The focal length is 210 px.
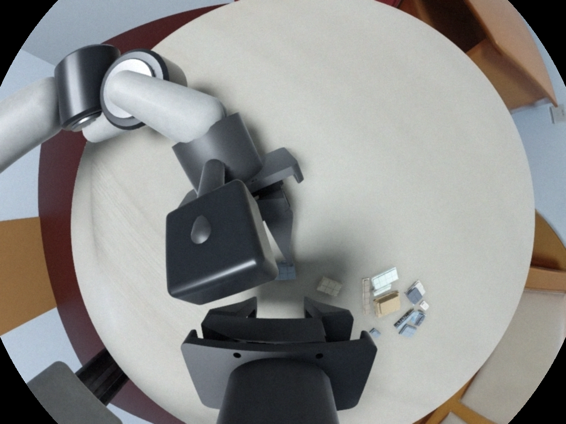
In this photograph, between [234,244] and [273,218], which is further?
[273,218]

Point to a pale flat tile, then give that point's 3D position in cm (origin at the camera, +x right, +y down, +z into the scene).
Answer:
(381, 282), at (10.9, 7.8, 21.1)

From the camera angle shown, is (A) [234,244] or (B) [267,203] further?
(B) [267,203]

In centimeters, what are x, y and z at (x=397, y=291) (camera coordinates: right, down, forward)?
(13.4, 9.4, 21.4)

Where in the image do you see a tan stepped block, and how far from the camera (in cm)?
(388, 304), 20.4 cm

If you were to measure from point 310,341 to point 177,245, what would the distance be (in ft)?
0.252

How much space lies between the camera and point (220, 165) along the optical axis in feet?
0.401

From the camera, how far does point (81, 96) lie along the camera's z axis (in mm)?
85

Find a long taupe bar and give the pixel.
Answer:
(365, 294)

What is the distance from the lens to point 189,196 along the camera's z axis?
0.177 metres

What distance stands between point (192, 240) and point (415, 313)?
26.7 centimetres

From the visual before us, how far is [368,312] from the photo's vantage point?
0.702ft

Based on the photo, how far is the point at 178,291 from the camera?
0.068m

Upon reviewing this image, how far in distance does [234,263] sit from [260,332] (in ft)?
0.202

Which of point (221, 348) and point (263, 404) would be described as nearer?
point (263, 404)

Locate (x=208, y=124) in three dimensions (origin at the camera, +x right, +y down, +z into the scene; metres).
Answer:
(-0.045, -0.053, 0.117)

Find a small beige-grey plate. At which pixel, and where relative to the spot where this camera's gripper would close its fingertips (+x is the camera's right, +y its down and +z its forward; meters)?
(325, 286), offset (0.047, -0.008, 0.022)

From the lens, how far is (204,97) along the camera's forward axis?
0.372 feet

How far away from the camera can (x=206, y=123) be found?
0.116 metres

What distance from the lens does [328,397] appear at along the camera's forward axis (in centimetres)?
6.9

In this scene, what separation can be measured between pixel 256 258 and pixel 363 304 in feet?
0.660
